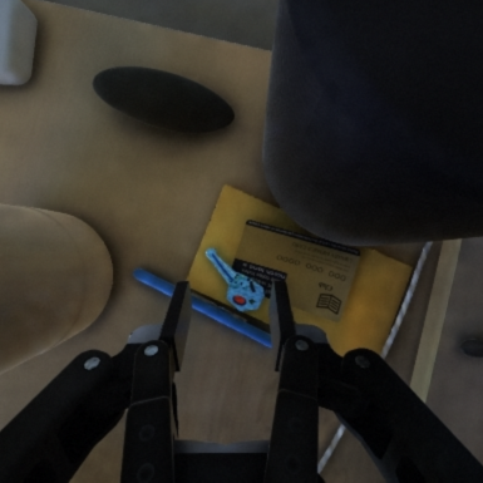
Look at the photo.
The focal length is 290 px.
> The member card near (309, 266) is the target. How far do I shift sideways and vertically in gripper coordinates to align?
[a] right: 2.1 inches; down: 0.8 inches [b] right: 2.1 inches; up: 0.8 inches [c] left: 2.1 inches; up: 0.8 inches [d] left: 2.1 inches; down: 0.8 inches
[a]
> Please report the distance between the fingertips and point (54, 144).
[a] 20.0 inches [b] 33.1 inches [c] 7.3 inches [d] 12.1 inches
[c]
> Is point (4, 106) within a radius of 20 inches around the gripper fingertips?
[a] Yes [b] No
[a]
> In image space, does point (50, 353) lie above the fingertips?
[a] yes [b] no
[b]
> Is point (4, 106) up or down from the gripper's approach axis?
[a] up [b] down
[a]
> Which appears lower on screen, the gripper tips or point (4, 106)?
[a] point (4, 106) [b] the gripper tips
[b]
